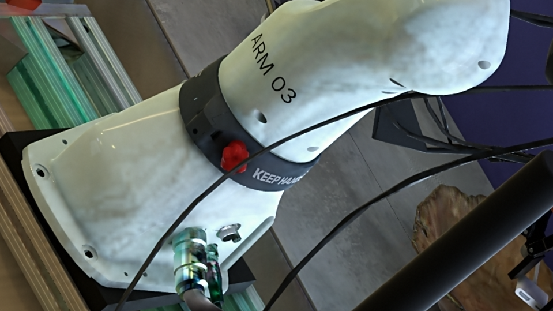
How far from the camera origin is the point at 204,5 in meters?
2.45

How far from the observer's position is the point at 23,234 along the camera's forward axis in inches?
75.10

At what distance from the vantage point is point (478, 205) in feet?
4.68

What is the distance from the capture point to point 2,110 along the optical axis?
194.7cm

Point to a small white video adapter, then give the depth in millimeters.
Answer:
(532, 289), 2336 millimeters

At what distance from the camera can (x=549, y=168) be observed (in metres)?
1.39

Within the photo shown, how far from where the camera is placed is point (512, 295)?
8.138ft

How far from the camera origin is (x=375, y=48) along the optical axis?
1.77m

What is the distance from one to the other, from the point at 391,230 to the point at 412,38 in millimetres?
715

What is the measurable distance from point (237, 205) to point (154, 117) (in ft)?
0.32

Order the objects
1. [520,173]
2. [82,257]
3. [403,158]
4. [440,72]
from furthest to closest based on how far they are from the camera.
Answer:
[403,158]
[82,257]
[440,72]
[520,173]

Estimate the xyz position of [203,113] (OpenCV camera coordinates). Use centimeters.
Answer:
(-5.8, -3.4, 187.4)

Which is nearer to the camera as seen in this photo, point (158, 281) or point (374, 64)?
point (374, 64)

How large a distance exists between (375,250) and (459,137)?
0.32 metres

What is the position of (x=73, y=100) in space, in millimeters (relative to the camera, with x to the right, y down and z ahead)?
(-177, -48, 2043)

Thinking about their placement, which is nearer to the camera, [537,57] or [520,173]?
[520,173]

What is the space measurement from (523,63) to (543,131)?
81 millimetres

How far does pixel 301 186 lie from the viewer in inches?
92.96
